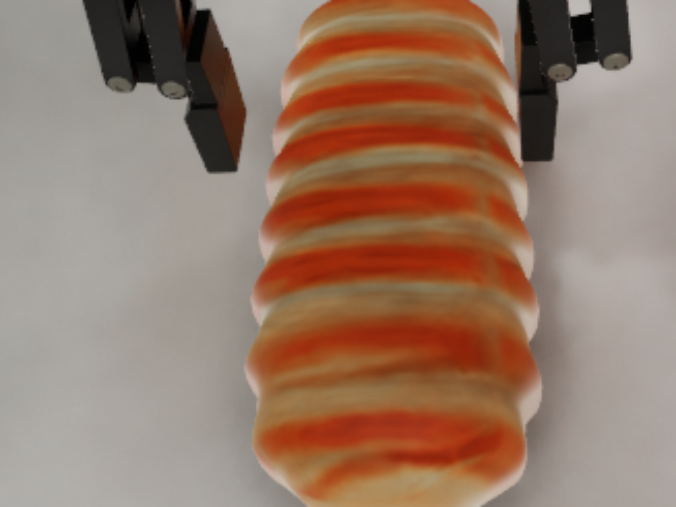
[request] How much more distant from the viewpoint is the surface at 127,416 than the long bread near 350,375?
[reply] around 4.8 cm
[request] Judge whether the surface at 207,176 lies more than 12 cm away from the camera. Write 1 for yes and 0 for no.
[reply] 1
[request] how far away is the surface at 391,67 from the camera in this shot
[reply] around 22.4 cm
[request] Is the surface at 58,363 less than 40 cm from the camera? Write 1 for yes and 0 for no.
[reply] 1
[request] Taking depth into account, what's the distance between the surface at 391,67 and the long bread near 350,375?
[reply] around 8.1 cm
